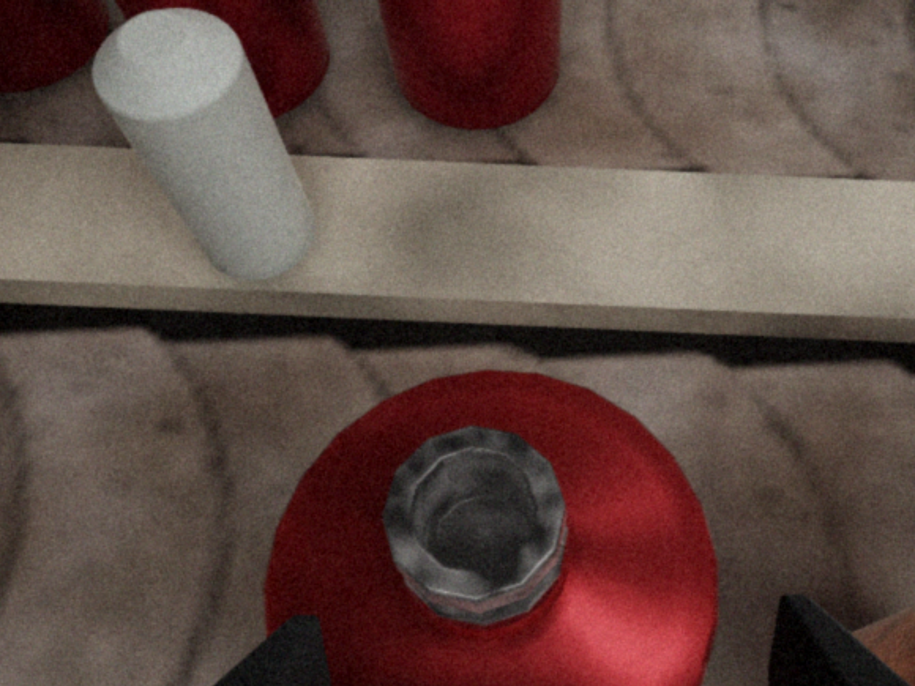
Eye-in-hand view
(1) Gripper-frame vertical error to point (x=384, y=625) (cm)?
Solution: down: 1.9
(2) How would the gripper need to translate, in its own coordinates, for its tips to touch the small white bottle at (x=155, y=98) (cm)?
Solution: left: 11.8, up: 2.8 and forward: 18.4
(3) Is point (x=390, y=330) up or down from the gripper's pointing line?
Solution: down
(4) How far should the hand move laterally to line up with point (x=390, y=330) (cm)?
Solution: left: 6.8
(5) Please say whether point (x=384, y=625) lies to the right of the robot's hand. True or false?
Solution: False.
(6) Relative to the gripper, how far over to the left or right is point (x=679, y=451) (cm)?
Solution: right: 4.8
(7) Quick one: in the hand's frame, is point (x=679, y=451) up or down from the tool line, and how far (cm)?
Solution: down: 10.7
